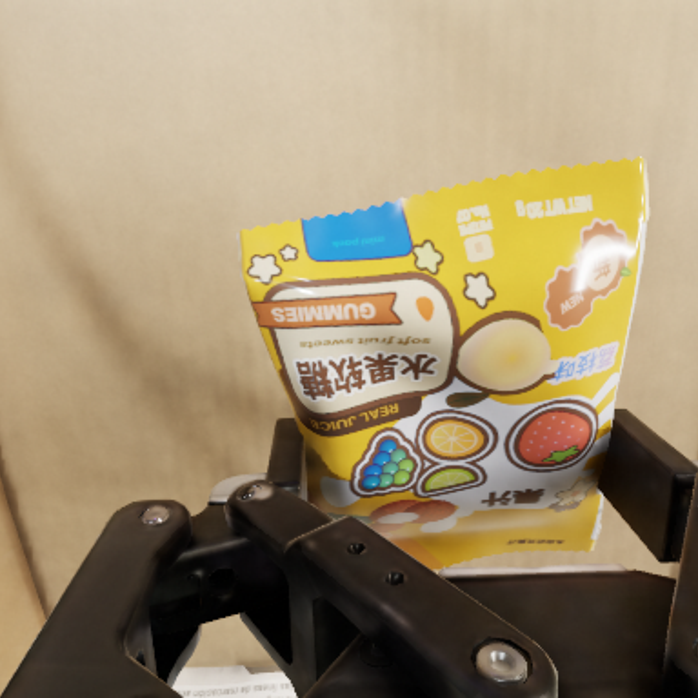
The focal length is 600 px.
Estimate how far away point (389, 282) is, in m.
0.124
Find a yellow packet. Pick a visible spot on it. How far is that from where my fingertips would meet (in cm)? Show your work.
Where the fingertips would meet: pixel (443, 436), depth: about 16.9 cm
Yellow packet: pixel (384, 337), depth: about 12.5 cm
Forward = object depth - fingertip depth = 12.5 - 16.9 = -4.4 cm
Right of the fingertips: about -2.0 cm
Down from the fingertips: about -2.7 cm
Total distance = sqrt(forward^2 + right^2 + down^2) = sqrt((-4.4)^2 + (-2.0)^2 + (-2.7)^2) = 5.5 cm
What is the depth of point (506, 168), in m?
0.198
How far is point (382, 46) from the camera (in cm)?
18.4
